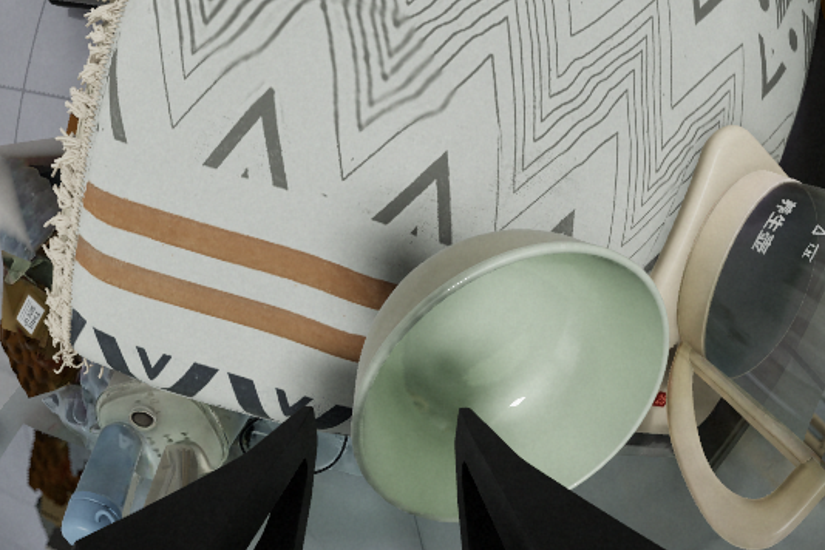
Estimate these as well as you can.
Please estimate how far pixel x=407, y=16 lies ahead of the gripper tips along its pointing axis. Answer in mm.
Approx. 105 millimeters
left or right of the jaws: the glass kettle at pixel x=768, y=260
Right
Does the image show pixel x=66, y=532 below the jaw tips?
Yes
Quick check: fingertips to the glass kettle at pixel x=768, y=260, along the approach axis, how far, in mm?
Approx. 63 millimeters
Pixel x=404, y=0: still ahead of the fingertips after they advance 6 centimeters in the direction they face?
Yes
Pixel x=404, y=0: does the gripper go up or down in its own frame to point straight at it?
Up
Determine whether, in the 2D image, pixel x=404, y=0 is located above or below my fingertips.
Above
